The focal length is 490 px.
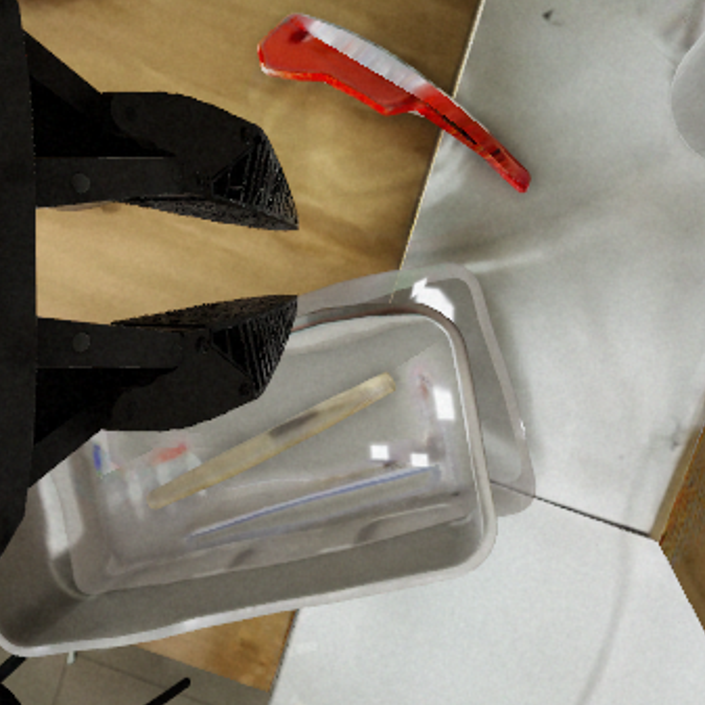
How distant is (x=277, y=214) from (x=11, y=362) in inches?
4.11

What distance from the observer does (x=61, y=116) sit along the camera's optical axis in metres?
0.107

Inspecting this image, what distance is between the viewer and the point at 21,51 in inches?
2.88

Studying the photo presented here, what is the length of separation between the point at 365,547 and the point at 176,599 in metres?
0.096

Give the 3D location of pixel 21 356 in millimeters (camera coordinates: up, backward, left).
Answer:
(3, -81, 38)

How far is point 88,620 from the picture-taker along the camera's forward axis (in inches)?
12.64

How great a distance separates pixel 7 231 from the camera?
0.250 ft

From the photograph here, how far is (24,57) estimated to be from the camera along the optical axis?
7.3cm

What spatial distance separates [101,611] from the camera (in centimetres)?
32.5

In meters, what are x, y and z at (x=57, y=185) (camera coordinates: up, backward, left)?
(0.033, -0.098, 0.044)

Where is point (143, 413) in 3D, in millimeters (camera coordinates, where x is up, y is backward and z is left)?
(-8, -124, 36)

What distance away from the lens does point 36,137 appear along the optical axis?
4.07 inches

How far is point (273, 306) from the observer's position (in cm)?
17.2

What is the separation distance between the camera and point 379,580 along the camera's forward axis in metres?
0.248
